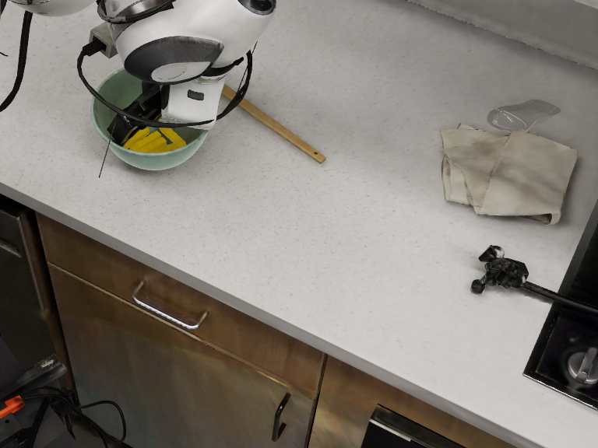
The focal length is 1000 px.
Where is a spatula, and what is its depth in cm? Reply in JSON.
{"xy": [265, 120], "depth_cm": 141.8}
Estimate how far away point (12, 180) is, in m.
1.37
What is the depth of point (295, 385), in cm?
140.0
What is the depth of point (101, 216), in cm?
133.0
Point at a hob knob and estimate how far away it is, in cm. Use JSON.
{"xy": [581, 363], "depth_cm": 118.6}
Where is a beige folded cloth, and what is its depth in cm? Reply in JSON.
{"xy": [525, 168], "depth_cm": 135.2}
